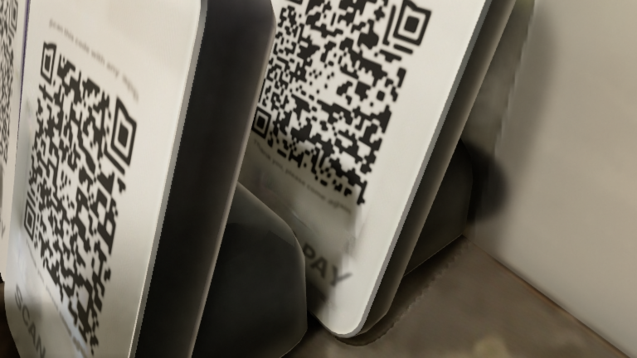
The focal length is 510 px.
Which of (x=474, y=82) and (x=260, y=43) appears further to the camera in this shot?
(x=474, y=82)

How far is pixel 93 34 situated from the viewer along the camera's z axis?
120 millimetres

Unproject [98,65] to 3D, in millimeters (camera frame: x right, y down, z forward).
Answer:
(-51, -27, 119)

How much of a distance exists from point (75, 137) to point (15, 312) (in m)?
0.09

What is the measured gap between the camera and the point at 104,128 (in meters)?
0.12

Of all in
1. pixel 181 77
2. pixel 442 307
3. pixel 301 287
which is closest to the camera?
pixel 181 77

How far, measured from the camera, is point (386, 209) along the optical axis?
0.16m

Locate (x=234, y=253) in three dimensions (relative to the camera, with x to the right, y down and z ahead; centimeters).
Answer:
(-2.6, 2.3, 15.6)

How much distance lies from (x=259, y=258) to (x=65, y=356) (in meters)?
0.06

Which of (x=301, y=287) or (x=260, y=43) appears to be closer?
(x=260, y=43)

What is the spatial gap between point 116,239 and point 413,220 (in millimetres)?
85

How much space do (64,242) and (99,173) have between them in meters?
0.03

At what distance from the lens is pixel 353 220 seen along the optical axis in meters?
0.17

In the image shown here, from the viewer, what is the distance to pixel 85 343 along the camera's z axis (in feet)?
0.43

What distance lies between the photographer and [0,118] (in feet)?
0.67

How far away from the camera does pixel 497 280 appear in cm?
20.2

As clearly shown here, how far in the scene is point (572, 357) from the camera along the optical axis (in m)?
0.17

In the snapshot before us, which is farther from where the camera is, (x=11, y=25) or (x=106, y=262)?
(x=11, y=25)

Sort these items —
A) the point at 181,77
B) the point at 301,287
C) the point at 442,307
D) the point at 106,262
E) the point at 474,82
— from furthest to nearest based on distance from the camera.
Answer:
the point at 442,307 > the point at 301,287 > the point at 474,82 > the point at 106,262 > the point at 181,77

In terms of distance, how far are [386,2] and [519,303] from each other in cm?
12.1

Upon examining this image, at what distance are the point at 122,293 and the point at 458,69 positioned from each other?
0.10 m

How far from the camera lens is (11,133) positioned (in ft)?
0.61

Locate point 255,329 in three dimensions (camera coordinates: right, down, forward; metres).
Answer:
(-0.020, 0.048, 0.161)
